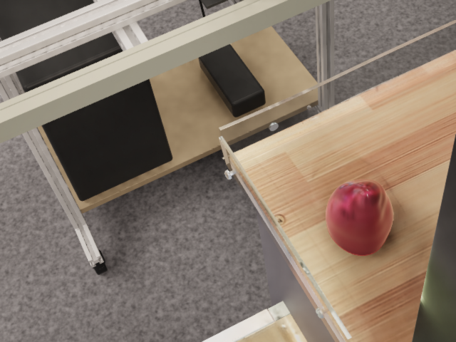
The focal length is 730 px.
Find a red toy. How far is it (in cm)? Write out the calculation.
Location: (371, 209)
Edges: (325, 217), (393, 217)
Size in the image = 393 - 325 = 68 px
Real size: about 4.0 cm
Depth = focal length * real size / size in the image = 730 * 4.0 / 68 = 42.9 cm
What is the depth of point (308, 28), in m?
1.43
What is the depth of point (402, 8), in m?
1.43
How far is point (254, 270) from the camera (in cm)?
112.6
